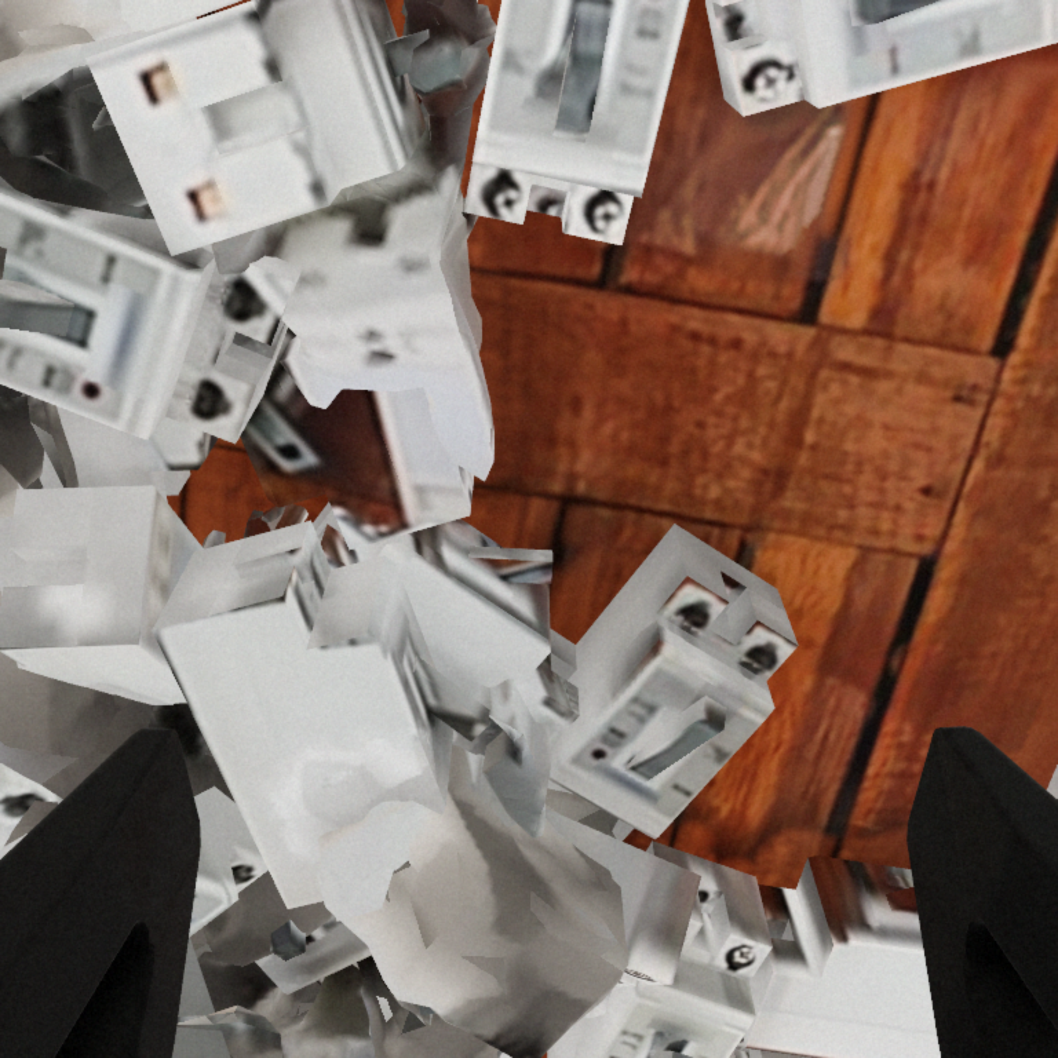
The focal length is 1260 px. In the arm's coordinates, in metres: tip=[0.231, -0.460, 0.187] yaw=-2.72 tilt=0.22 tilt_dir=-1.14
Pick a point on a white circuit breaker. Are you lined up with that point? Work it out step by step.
White circuit breaker: pixel (291, 109)
Where the gripper would land: (540, 254)
Error right in the image ~ -0.040 m
Error up in the image ~ 0.038 m
Image right, in the arm's axes = (cos(yaw), sin(yaw)) = (cos(-2.72), sin(-2.72)) = (-0.912, -0.409)
Image up, in the arm's axes = (-sin(yaw), cos(yaw)) = (0.409, -0.912)
Move = error right * image right + error up * image up = -0.040 * (-0.912, -0.409) + 0.038 * (0.409, -0.912) = (0.052, -0.018) m
Target = tip + move = (0.231, -0.460) + (0.052, -0.018) = (0.283, -0.478) m
Length of the move = sqrt(0.052**2 + (-0.018)**2) = 0.055 m
Lined up (within 0.02 m)? 0.055 >= 0.02, so no
